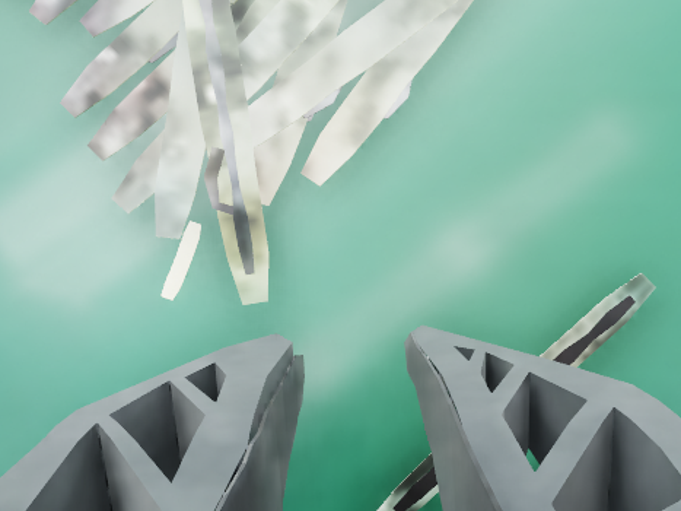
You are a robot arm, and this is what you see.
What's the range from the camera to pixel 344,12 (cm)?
Roughly 16.3 centimeters

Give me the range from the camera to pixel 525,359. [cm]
Roughly 10.6 centimeters

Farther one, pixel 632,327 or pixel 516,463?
Pixel 632,327

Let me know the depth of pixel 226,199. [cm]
Roughly 15.0 centimeters

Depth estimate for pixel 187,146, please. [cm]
Roughly 15.3 centimeters

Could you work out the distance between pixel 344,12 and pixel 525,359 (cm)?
Roughly 8.6 centimeters

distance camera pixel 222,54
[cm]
Roughly 15.2 centimeters

